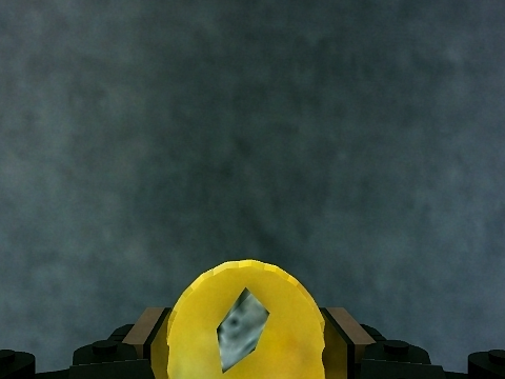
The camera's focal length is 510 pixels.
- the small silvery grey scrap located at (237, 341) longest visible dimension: 21 millimeters.
